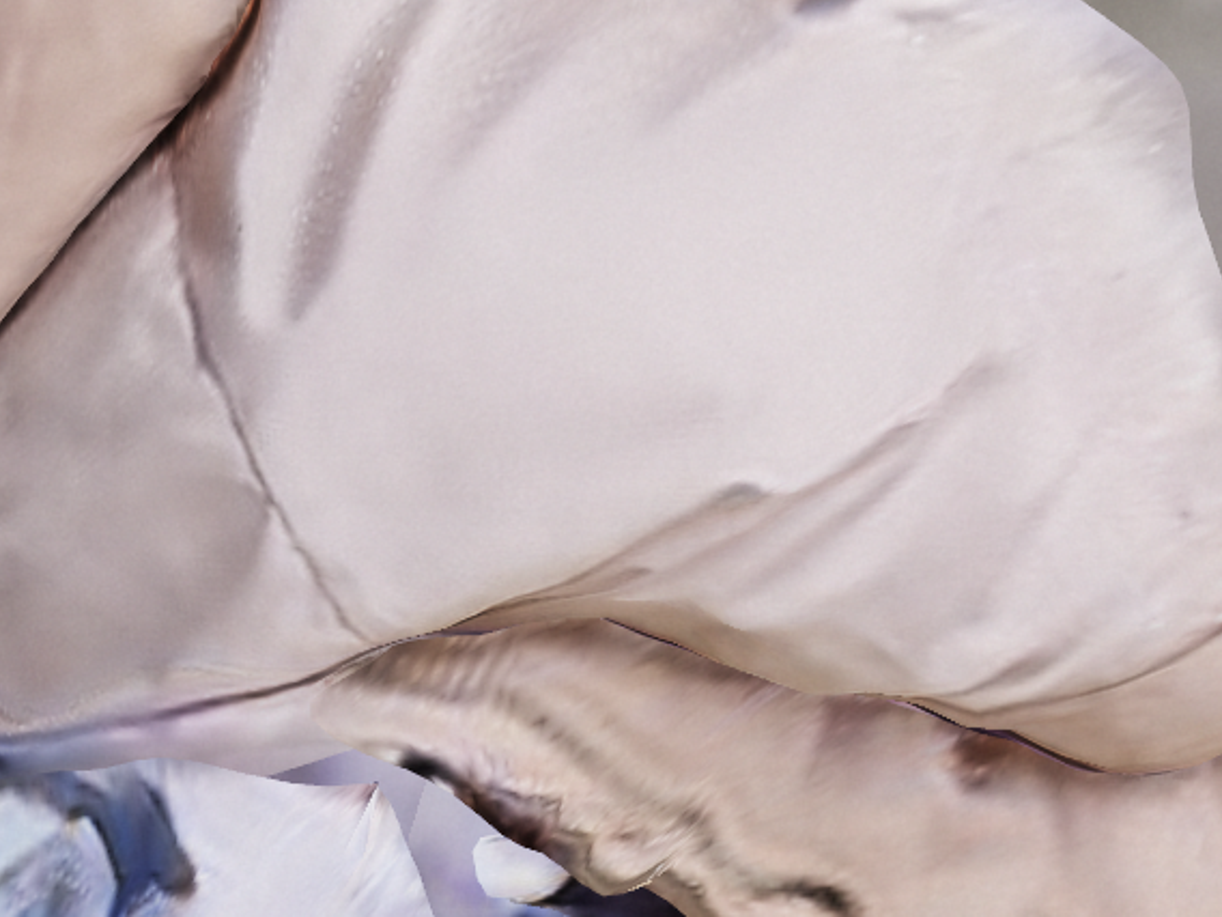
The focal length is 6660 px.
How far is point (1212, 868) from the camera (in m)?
1.416
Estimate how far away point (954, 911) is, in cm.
138.0
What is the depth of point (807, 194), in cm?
128.2
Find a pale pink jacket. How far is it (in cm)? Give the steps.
Location: (908, 201)
Edge pixels: (17, 299), (1221, 276)
Apparent size = √((1221 − 17)² + (299 − 276)²) = 1204 px
Real size ≈ 25.1 cm
Depth = focal length × real size ÷ apparent size = 6660 × 25.1 ÷ 1204 = 138.8 cm
